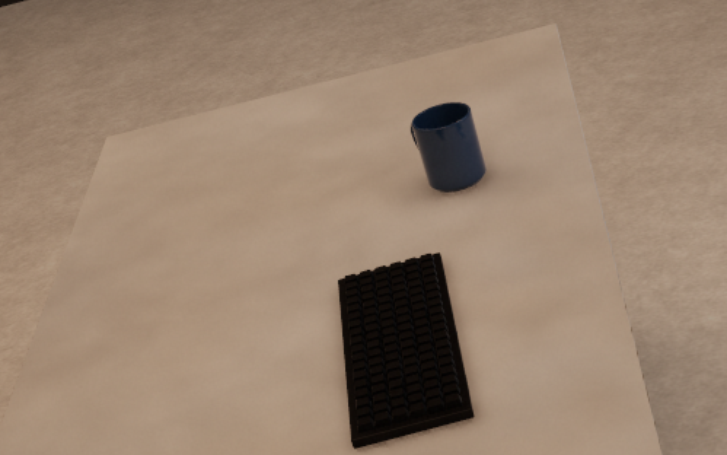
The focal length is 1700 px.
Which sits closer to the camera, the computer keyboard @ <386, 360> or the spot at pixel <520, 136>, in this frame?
computer keyboard @ <386, 360>

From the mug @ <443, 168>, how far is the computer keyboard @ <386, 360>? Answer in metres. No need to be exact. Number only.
0.4

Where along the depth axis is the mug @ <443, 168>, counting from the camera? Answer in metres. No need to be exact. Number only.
2.2

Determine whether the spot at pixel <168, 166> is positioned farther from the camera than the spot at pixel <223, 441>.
Yes

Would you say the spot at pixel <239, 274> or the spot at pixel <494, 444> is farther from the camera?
spot at pixel <239, 274>

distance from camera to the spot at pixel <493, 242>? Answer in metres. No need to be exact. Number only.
2.1

